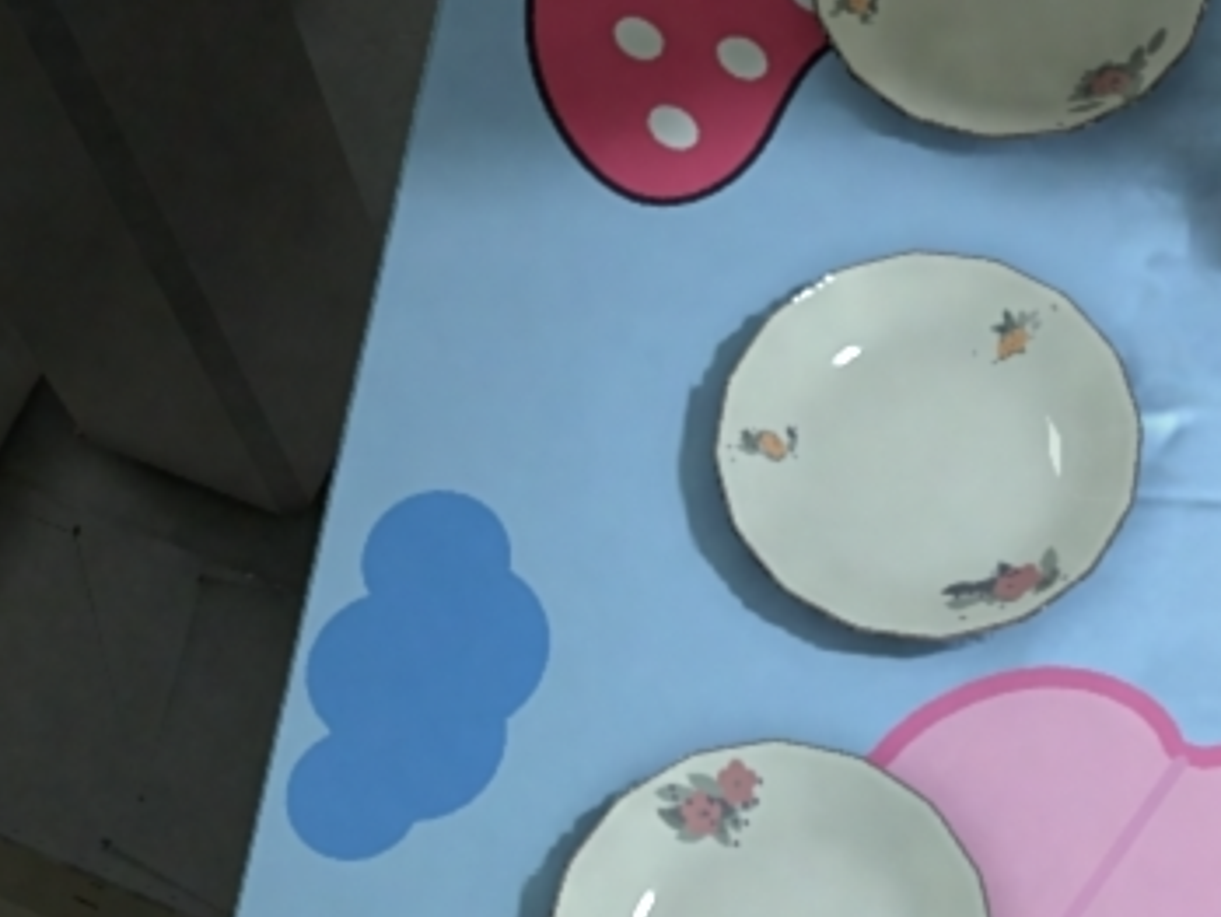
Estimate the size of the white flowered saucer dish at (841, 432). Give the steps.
Actual size ~ 11.4 cm
Edges: (724, 497), (1132, 395)
Apparent size = sqrt((1132 - 724)**2 + (497 - 395)**2) = 421 px
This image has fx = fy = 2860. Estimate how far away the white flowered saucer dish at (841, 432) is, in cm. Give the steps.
Depth = focal length * actual size / apparent size = 2860 * 11.4 / 421 = 77.4 cm
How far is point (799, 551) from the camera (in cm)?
77.4
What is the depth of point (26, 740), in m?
1.286
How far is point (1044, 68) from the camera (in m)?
0.825
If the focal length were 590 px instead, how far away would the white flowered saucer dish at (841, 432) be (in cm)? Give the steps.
Depth = focal length * actual size / apparent size = 590 * 11.4 / 421 = 16.0 cm
